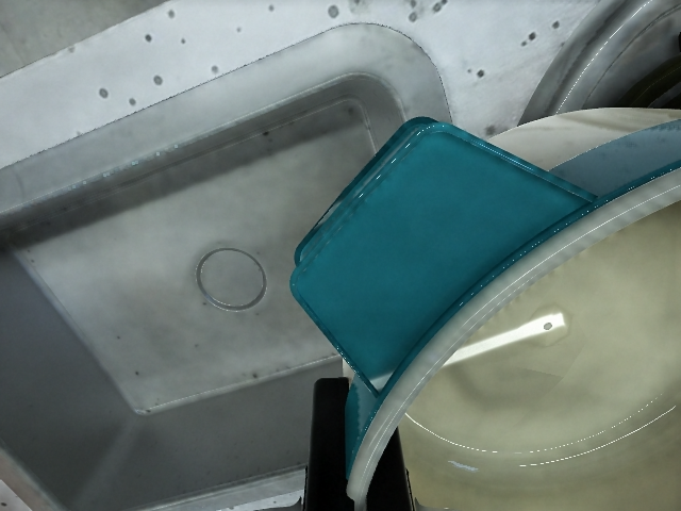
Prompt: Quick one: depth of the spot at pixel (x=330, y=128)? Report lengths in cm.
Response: 19.7 cm.

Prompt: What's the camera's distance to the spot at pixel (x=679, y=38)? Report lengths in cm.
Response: 11.5 cm.

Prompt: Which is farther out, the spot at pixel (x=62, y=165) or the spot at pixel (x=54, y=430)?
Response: The spot at pixel (x=54, y=430).

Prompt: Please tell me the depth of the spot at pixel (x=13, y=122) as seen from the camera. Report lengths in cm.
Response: 13.4 cm.

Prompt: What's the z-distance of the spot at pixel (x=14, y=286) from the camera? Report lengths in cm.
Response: 22.0 cm.

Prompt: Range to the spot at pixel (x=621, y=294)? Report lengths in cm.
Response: 11.2 cm.

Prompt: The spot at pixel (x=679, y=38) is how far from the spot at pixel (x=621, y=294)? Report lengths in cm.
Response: 7.5 cm.

